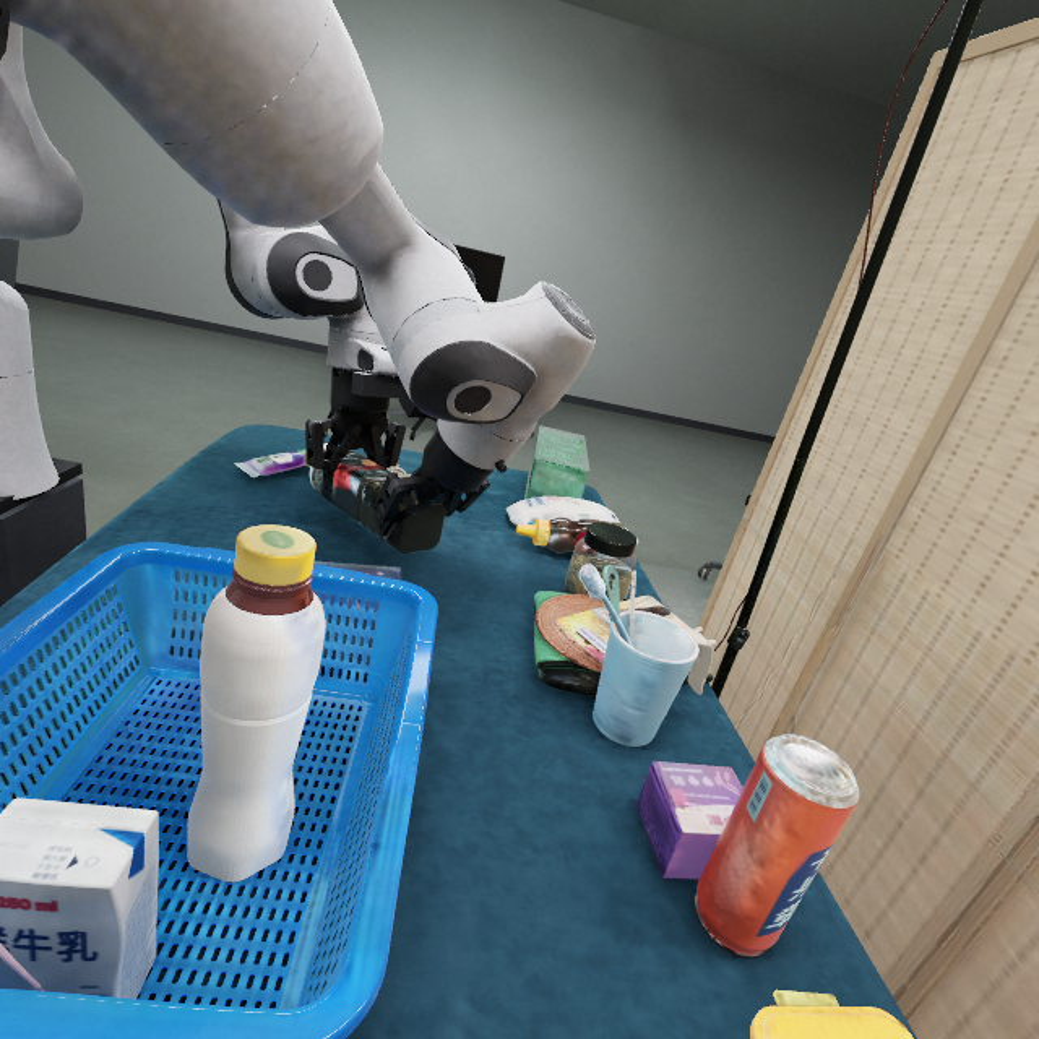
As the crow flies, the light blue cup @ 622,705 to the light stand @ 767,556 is 0.618m.
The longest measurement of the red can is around 0.152m.
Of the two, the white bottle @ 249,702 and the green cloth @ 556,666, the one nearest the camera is the white bottle.
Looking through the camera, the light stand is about 1.044m away.
